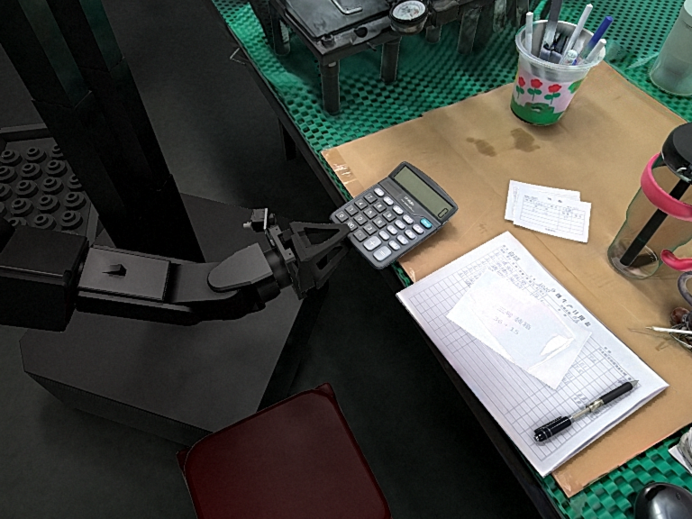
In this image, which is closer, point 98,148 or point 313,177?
point 98,148

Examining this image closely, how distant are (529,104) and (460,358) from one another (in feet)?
1.53

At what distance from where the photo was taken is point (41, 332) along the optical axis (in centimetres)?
123.1

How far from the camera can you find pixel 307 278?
0.70 metres

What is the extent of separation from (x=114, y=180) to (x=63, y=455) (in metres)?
0.82

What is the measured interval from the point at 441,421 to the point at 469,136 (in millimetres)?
798

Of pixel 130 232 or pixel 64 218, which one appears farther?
pixel 64 218

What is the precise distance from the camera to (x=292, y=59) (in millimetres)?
1001

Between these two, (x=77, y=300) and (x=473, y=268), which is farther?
(x=473, y=268)

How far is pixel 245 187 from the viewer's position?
1.85 meters

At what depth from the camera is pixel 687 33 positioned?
0.85m

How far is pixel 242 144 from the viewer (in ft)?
6.50

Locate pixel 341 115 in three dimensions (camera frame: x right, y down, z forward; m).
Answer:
(-0.009, -0.251, 0.902)

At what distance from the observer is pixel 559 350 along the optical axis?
0.62 meters

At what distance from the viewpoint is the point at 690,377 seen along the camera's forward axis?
0.61 metres

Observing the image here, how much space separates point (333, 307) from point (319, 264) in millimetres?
242

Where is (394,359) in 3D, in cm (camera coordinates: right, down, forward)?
(13.6, 28.3, 145.2)
